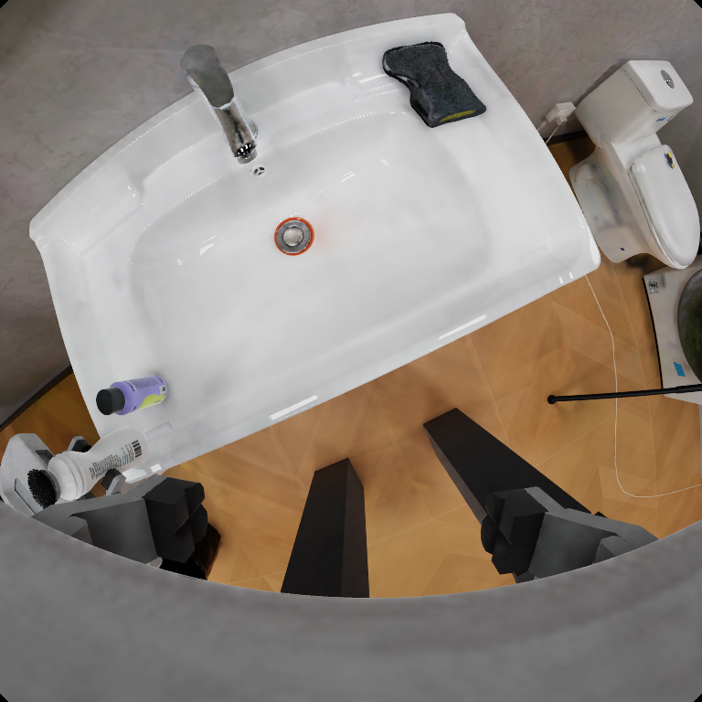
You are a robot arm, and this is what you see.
offset to the point at (x=485, y=309), gripper frame	16.9 cm to the right, 8.2 cm up, 32.4 cm forward
offset to the tap near (x=197, y=64), gripper frame	15.3 cm to the left, 32.5 cm up, 15.8 cm forward
left or right from the fingertips to the white bottle near (x=123, y=457)	Left
alignment offset from the gripper axis to the point at (x=385, y=281)	4.9 cm to the right, 13.0 cm up
the purple bottle near (x=138, y=392) left/right from fingers	27.0 cm to the left
the point at (x=167, y=389) L-R distance from jaws	26.9 cm to the left
